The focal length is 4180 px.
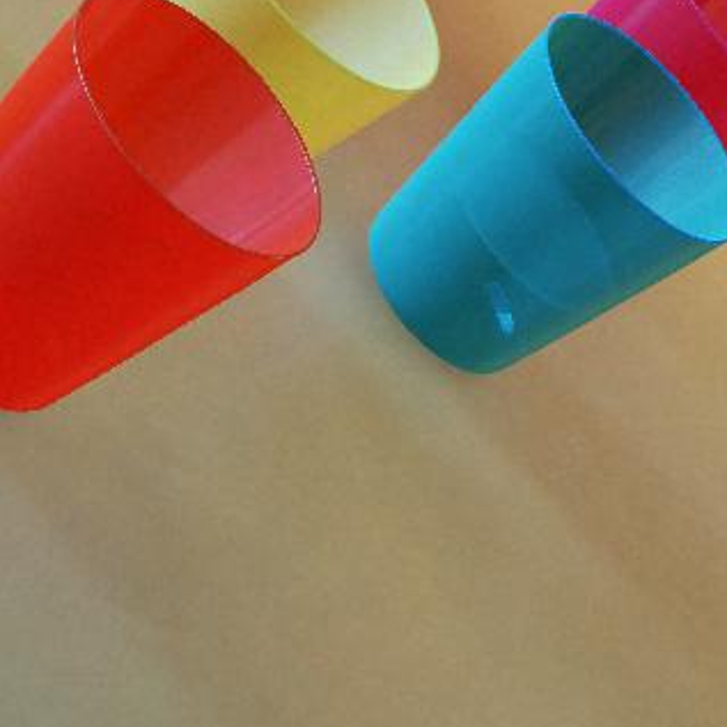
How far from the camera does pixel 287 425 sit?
1.092 m

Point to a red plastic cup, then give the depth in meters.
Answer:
[33,251], 0.954 meters

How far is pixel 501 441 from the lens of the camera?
117.1 centimetres

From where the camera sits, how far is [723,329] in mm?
1320

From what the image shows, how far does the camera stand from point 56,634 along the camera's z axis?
0.963m

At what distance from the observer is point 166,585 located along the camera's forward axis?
39.65 inches

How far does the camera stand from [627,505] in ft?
3.948

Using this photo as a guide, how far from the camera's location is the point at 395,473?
1118 millimetres

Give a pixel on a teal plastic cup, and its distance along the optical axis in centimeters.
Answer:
(551, 168), 112.1 centimeters

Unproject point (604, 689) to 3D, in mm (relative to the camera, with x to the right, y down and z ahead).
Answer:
(65, 87, 1132)

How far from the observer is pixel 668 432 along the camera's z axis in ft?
4.100
